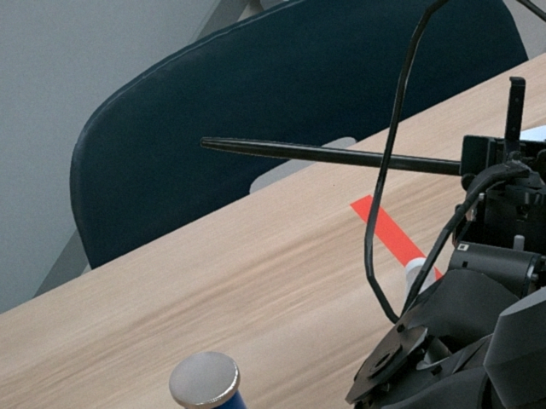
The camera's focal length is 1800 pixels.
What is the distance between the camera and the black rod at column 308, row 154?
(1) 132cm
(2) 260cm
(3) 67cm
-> 1
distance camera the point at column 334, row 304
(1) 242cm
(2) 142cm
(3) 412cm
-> 2
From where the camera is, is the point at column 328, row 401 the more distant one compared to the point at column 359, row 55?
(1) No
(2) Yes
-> 1
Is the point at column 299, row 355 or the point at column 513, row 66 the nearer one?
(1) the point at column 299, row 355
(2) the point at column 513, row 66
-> 1
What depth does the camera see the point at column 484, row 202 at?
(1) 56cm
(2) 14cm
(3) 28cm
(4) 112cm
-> 4
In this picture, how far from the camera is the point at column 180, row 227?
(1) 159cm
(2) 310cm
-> 1
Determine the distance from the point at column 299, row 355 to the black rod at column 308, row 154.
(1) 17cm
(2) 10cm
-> 1
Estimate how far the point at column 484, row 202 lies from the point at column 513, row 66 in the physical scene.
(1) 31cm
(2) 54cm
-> 2
